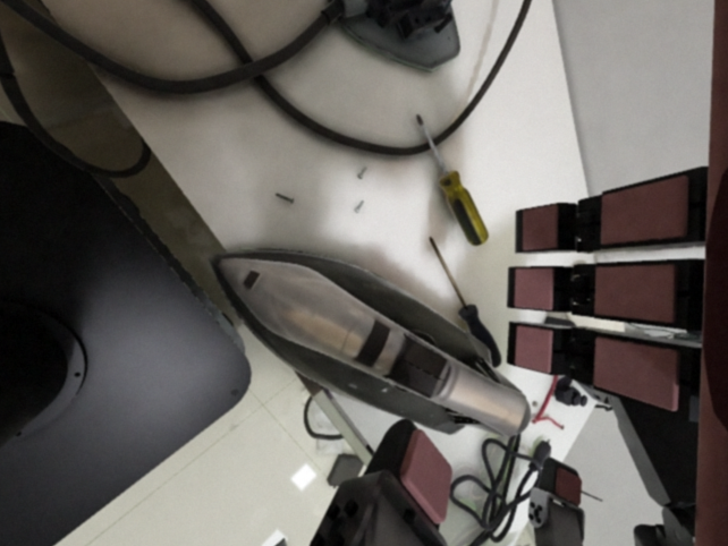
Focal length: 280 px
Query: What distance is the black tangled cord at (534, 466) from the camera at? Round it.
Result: 15 inches
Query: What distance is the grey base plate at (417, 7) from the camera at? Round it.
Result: 10 inches
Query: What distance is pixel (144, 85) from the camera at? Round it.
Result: 7 inches
